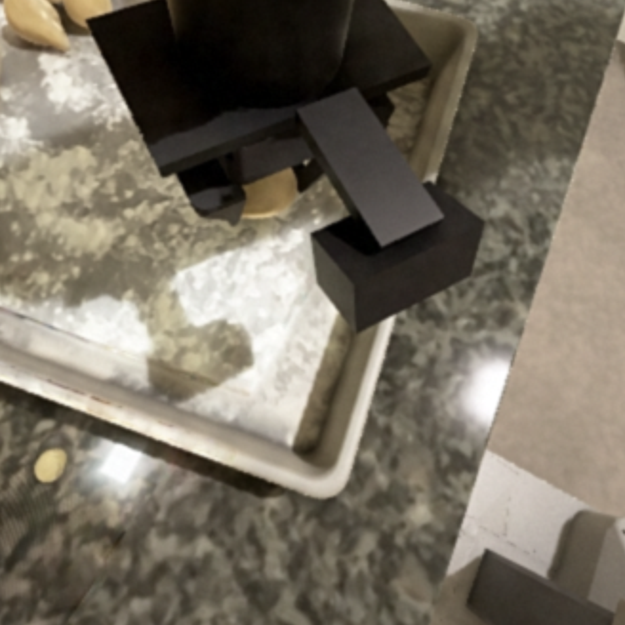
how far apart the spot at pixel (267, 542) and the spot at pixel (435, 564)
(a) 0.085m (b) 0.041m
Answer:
(a) 0.085m
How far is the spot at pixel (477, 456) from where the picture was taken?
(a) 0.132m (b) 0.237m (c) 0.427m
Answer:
(b) 0.237m
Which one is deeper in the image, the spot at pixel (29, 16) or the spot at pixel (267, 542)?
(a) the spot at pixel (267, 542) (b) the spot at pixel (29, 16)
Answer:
(b) the spot at pixel (29, 16)
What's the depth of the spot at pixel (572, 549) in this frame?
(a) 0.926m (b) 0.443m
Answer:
(a) 0.926m
